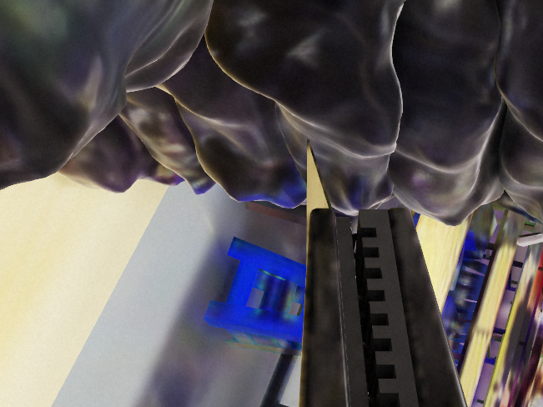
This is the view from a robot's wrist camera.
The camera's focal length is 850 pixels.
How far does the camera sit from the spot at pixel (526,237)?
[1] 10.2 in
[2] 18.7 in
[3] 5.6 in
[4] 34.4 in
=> [4] 34.4 in
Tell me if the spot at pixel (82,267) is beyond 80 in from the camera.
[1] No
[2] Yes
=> [1] No
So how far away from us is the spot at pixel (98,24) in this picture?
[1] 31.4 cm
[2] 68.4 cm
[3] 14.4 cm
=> [1] 31.4 cm
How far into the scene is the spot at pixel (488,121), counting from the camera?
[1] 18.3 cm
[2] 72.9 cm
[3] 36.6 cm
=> [2] 72.9 cm
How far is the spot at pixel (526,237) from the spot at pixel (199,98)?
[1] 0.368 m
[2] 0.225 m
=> [1] 0.368 m
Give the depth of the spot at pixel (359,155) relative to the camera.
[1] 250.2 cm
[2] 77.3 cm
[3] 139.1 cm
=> [2] 77.3 cm
